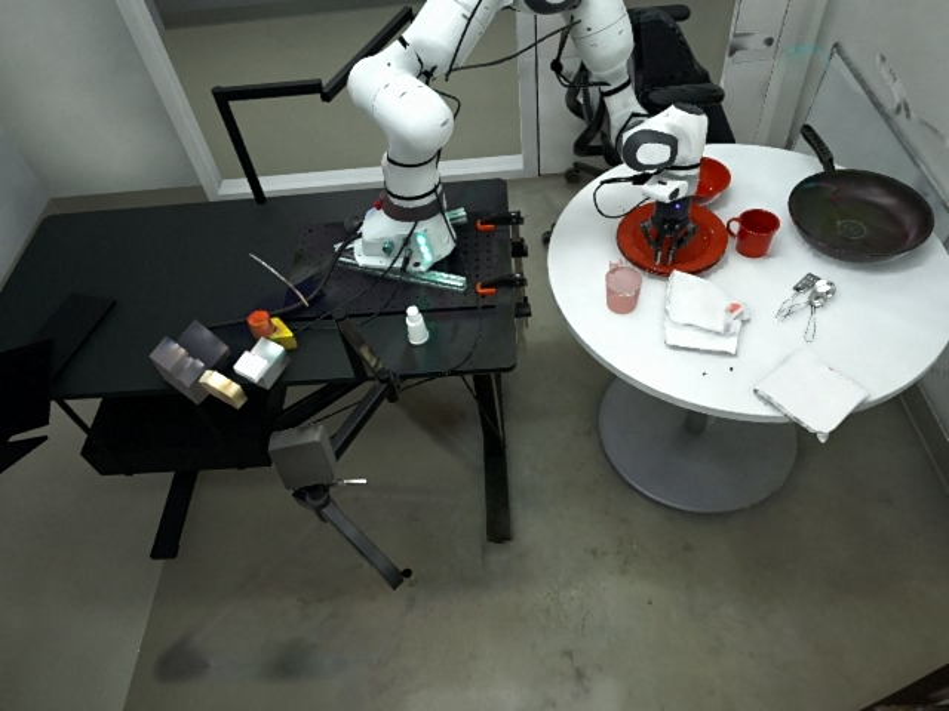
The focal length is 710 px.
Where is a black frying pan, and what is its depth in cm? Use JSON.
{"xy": [826, 218], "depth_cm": 173.1}
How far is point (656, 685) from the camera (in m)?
1.776
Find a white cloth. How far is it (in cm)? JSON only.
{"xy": [826, 388], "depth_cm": 139.4}
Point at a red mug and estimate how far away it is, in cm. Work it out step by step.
Location: (758, 240)
Edge pixels: (746, 211), (766, 253)
Span in the image = √((766 − 746)² + (253 − 211)²) = 47 px
True span ≈ 10.9 cm
Distance = focal length × true span / span in the image = 710 × 10.9 / 47 = 164.7 cm
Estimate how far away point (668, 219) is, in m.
1.565
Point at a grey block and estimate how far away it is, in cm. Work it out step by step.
Location: (187, 353)
Edge pixels: (170, 385), (213, 334)
Span in the image = √((213 − 170)² + (385 − 334)²) = 67 px
True span ≈ 13.2 cm
Distance = focal length × true span / span in the image = 710 × 13.2 / 67 = 139.9 cm
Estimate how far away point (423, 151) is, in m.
1.253
